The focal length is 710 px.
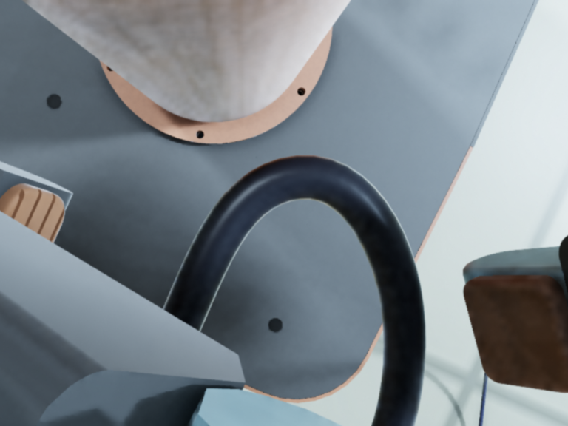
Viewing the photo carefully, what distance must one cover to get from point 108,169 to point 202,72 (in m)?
0.339

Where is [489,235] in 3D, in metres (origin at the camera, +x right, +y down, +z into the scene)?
(0.254, 0.028, 0.895)

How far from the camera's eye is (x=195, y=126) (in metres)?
0.569

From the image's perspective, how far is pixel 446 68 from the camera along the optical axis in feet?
1.943

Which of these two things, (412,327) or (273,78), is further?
(273,78)

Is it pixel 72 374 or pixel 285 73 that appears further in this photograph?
pixel 285 73

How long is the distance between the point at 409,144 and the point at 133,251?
24.5 cm

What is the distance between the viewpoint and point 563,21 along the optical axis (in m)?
0.884

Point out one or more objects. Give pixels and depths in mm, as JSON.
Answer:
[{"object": "large scissors", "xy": [333, 191], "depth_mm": 122}]

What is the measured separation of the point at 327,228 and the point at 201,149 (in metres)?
0.123

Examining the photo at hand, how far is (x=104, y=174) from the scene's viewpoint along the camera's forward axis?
0.579m

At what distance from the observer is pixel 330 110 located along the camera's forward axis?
0.588 meters

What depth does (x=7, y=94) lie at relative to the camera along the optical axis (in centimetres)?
56.9

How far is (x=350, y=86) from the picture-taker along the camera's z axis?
0.588 meters

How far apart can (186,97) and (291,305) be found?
27.7 centimetres

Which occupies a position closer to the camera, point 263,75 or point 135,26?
point 135,26

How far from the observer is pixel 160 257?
587mm

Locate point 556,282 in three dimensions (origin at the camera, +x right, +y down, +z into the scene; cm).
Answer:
(4.2, 1.1, 11.2)
